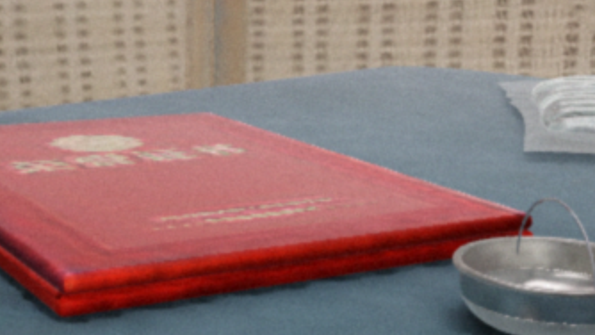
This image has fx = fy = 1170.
| the small metal strainer near column 533, row 305 range from camera (centimetres) | 27.1 |
| direct distance pixel column 391, row 200–the red certificate booklet near column 56, row 232 (centimetres) | 11.0 |
| lens-to-red certificate booklet near column 56, row 232 distance (centimetres) | 32.2 |
| pixel column 228, row 13 z-depth (centimetres) | 111.2 |
| the small metal strainer near column 533, row 305 ↔ pixel column 328, row 221 distance (centimetres) | 8.7 |
| closest to lens, pixel column 391, row 200 or pixel column 123, row 332 | pixel column 123, row 332 |
| pixel column 228, row 13 → pixel column 367, row 47 length (centimetres) | 13.9 |
